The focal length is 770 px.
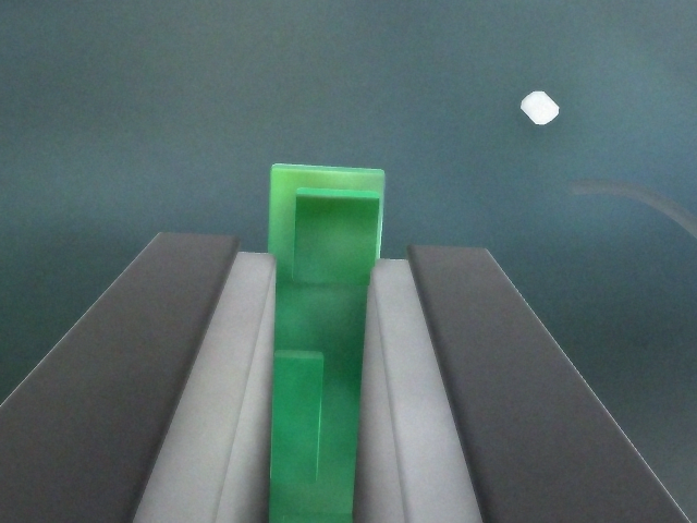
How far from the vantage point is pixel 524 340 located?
45mm

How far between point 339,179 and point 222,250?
0.010 meters

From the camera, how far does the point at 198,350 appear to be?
1.68 inches

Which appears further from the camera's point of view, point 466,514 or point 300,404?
point 300,404

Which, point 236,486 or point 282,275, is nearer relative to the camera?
point 236,486

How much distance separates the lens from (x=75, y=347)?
41 mm

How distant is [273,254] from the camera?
0.060 m

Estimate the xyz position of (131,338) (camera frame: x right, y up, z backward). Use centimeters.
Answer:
(-1.2, -0.4, -4.2)

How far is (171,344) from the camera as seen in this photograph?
0.042m

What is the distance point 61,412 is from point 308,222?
0.027m

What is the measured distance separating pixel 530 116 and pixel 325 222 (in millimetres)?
125

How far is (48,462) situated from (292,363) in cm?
3.2

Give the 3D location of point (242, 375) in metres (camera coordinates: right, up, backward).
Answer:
(-0.006, -0.006, -0.041)

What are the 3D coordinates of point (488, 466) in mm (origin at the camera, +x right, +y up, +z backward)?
(6, -9, -32)

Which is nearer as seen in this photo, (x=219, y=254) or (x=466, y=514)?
(x=466, y=514)

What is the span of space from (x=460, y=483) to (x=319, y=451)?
0.035 meters

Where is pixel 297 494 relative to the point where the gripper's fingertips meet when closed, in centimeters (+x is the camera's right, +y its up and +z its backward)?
(-0.2, -0.8, -0.2)

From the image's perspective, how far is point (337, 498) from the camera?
68 mm

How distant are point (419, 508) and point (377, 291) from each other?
2.4 cm

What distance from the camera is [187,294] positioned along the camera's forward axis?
4.9cm

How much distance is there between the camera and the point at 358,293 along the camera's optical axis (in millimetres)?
61

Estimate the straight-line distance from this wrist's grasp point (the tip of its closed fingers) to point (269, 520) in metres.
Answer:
0.012

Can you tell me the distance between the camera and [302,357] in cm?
6.2
